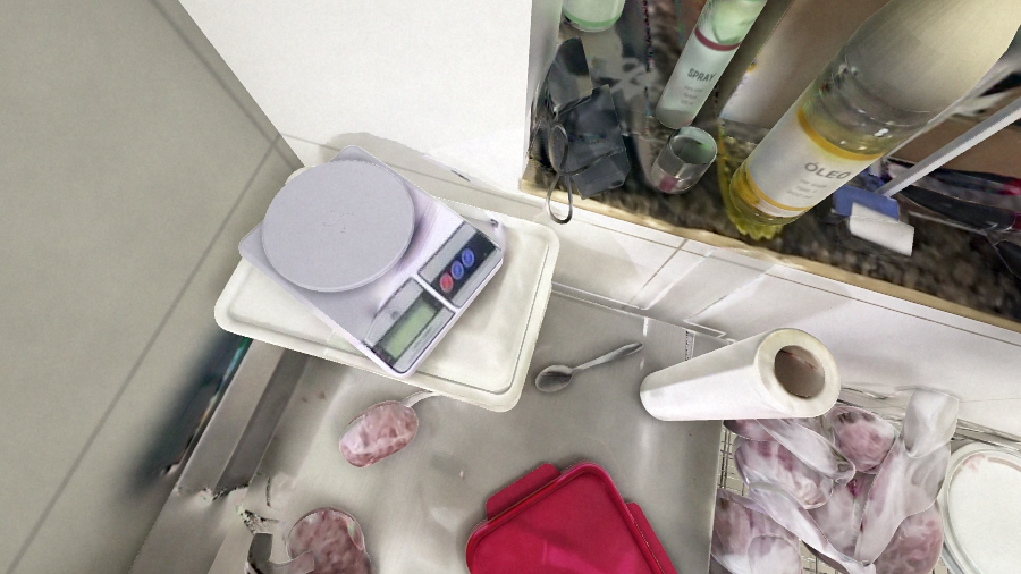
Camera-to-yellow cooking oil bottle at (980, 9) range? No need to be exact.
About 22 cm.
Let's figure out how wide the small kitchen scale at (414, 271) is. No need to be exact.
About 21 cm.
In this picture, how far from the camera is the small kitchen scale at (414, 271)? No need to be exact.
About 36 cm.
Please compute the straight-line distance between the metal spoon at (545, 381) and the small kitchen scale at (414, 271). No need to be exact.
About 31 cm.
